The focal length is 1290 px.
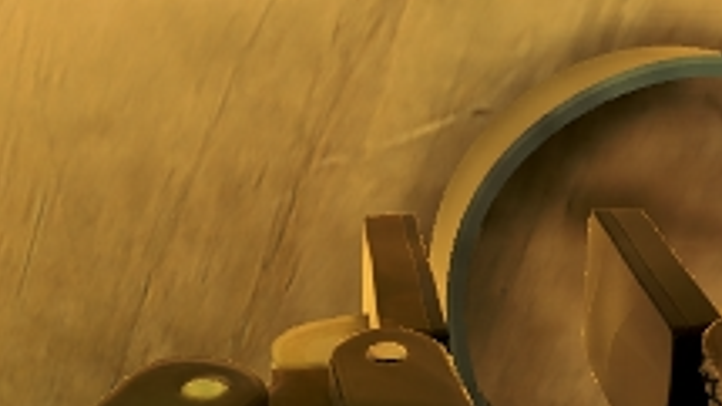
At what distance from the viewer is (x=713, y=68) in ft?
0.655

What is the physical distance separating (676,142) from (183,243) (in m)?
0.090

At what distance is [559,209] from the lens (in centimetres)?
23.0

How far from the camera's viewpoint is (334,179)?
231mm

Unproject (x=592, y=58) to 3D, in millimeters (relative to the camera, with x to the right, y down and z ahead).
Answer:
(40, -25, 223)

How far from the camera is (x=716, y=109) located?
0.739 ft

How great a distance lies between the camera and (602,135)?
22.7cm

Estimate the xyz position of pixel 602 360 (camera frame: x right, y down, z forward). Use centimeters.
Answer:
(3.1, 2.1, 16.9)

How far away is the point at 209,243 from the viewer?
235 millimetres

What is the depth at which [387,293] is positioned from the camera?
0.147 metres

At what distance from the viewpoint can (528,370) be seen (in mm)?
236

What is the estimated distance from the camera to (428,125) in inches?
9.00

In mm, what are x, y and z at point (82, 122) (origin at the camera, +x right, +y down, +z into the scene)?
(-50, -14, 232)
